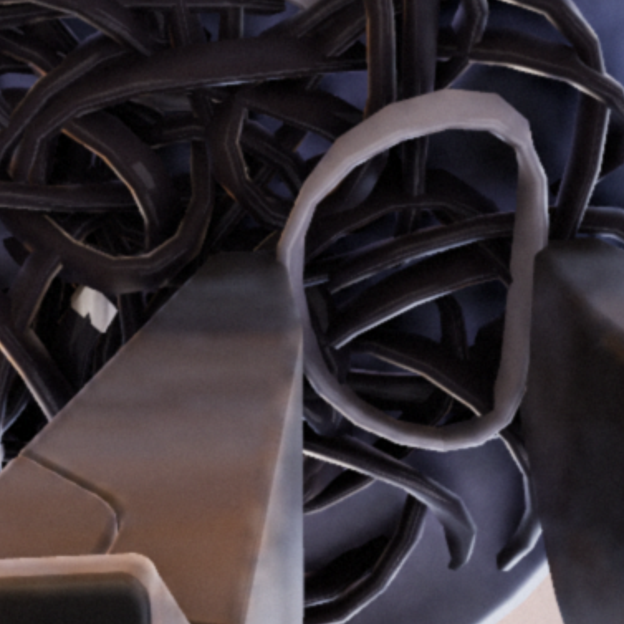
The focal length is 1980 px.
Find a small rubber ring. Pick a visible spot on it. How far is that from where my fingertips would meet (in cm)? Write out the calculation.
Where the fingertips would meet: pixel (391, 334), depth ≈ 11.7 cm
Small rubber ring: pixel (512, 384), depth ≈ 11.4 cm
Ahead = object depth - fingertip depth = 11.4 - 11.7 = -0.3 cm
Right of the fingertips ≈ 0.7 cm
Down from the fingertips ≈ 0.3 cm
Distance = √(ahead² + right² + down²) = √((-0.3)² + 0.7² + 0.3²) = 0.8 cm
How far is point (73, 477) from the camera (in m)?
0.08
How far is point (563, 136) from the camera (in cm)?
11.3
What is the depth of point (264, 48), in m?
0.11
